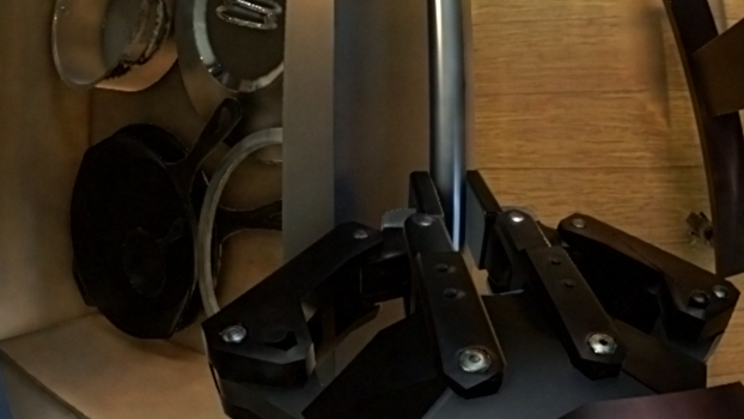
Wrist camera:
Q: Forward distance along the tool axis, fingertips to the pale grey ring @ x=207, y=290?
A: Around 21.4 cm.
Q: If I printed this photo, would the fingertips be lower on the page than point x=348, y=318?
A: No.
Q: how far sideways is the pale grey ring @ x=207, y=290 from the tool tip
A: 19.5 cm left.
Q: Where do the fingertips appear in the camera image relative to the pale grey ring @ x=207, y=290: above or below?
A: Above.
